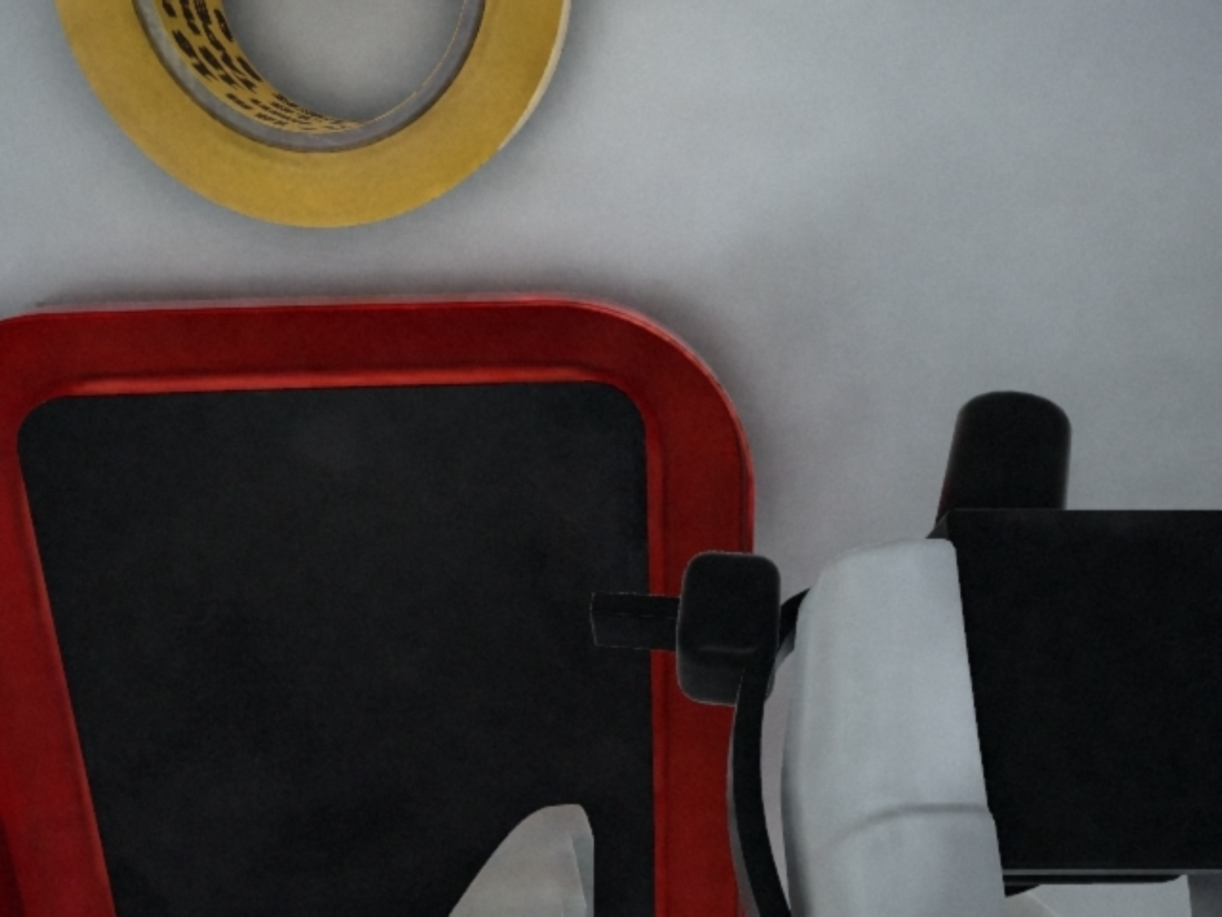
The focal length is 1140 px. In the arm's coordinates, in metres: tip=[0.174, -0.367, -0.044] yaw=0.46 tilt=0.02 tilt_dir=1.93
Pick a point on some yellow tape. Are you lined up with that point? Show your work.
Yellow tape: at (258, 138)
Going straight down, the gripper lands at: (712, 728)
Error right in the picture ≈ -0.041 m
Error up in the picture ≈ 0.066 m
Picture right, in the arm's axes = (cos(yaw), sin(yaw)) = (cos(0.46), sin(0.46)) = (0.896, 0.444)
Picture up, in the arm's axes = (-sin(yaw), cos(yaw)) = (-0.444, 0.896)
Move = error right × picture right + error up × picture up = -0.041 × (0.896, 0.444) + 0.066 × (-0.444, 0.896) = (-0.066, 0.041) m
New position = tip + move = (0.174, -0.367) + (-0.066, 0.041) = (0.108, -0.326) m
Distance to move = √((-0.066)² + 0.041²) = 0.078 m
Lined up (within 0.02 m)? 0.078 ≥ 0.02, so no
